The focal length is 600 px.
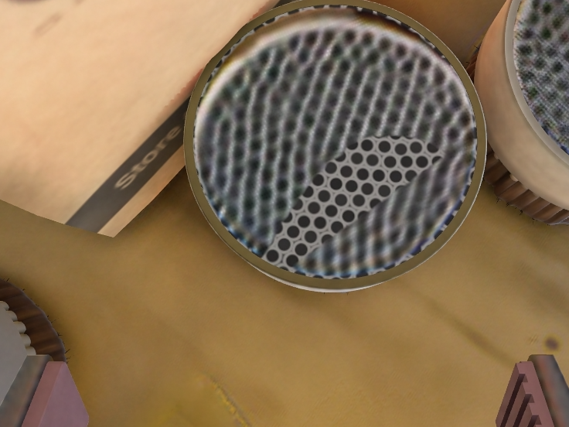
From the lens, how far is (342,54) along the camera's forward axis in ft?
0.540

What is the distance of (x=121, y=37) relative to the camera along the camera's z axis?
125 millimetres

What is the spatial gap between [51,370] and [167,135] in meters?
0.089

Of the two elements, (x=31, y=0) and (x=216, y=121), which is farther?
(x=216, y=121)

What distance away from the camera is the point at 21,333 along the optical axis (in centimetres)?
19.2

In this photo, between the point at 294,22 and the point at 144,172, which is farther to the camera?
the point at 144,172

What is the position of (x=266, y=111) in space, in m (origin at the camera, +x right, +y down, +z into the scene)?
(-0.005, -0.027, 0.163)

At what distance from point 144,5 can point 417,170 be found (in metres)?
0.079

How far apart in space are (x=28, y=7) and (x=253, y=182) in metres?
0.073

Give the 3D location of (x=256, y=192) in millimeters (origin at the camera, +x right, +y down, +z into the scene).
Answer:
(-7, -6, 160)

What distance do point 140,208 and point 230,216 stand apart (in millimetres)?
58

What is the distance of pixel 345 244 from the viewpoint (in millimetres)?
157

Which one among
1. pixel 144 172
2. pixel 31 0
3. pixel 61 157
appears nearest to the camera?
pixel 31 0

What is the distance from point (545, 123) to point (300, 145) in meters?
0.066

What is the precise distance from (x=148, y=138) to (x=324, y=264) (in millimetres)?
62

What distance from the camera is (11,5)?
97 mm

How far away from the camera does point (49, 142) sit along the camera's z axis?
13.9 centimetres

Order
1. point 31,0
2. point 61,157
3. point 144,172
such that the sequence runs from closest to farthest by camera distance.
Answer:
point 31,0 → point 61,157 → point 144,172

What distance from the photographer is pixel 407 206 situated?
0.157 m

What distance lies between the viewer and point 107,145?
0.519 feet

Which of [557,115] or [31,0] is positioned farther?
[557,115]

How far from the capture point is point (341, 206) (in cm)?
15.8

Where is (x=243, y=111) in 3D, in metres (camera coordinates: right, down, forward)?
(-0.011, -0.027, 0.163)
